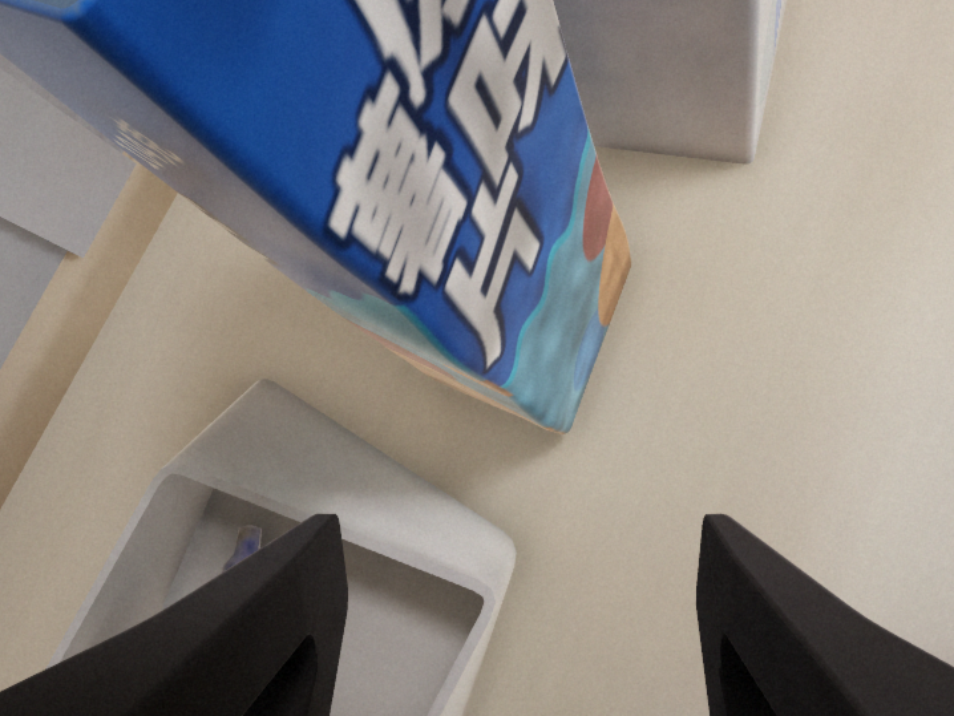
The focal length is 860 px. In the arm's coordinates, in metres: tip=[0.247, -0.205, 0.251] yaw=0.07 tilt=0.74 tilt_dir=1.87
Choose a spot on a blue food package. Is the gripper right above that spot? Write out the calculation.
Blue food package: pixel (330, 83)
Going straight down, the gripper lands at: (649, 570)
Offset right in the picture ≈ -0.021 m
Offset up in the picture ≈ 0.057 m
Picture right, in the arm's axes = (cos(yaw), sin(yaw)) = (cos(0.07), sin(0.07)) = (0.998, 0.070)
Picture up, in the arm's axes = (-sin(yaw), cos(yaw)) = (-0.070, 0.998)
Move = offset right × picture right + offset up × picture up = -0.021 × (0.998, 0.070) + 0.057 × (-0.070, 0.998) = (-0.025, 0.055) m
Target = tip + move = (0.247, -0.205) + (-0.025, 0.055) = (0.222, -0.150) m
Length of the move = √((-0.025)² + 0.055²) = 0.060 m
Lined up (within 0.02 m)? 0.060 ≥ 0.02, so no
